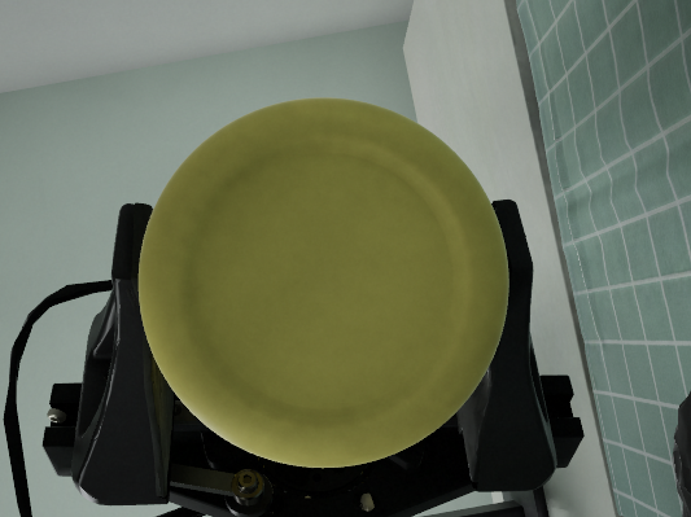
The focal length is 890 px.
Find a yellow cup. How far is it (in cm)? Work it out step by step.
Location: (355, 277)
Edges: (139, 282), (509, 282)
Size in pixels = 509 - 139 = 370 px
Physical size ≈ 5.6 cm
Depth = focal length × physical size / size in pixels = 890 × 5.6 / 370 = 13.5 cm
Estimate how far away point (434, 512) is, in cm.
139.9
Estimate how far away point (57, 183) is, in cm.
140.3
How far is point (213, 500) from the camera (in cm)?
23.5
